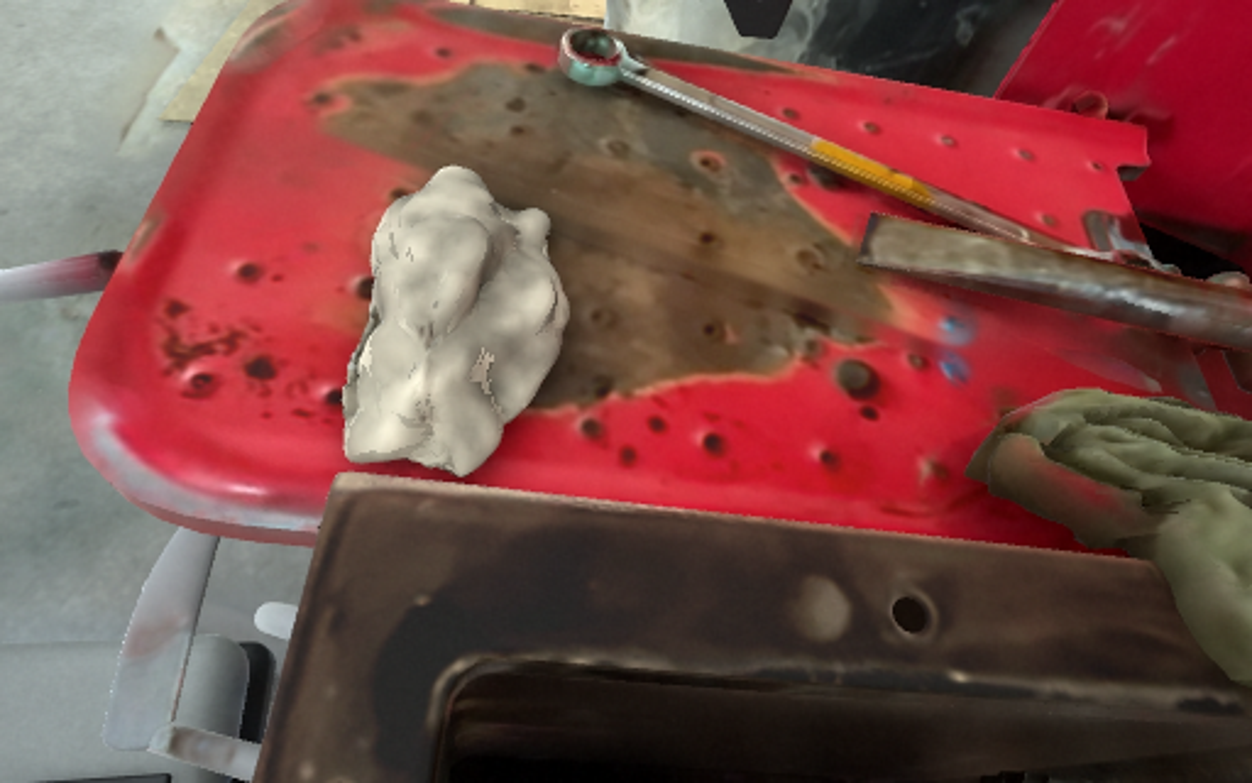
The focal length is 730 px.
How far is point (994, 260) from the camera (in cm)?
29.0
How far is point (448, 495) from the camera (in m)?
0.159
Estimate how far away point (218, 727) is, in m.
0.740
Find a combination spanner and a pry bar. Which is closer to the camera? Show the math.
Combination spanner: pixel (575, 72), depth: about 32.6 cm
Pry bar: pixel (1035, 282), depth: about 28.3 cm
Compare the depths: 28.3 < 32.6
Closer: pry bar
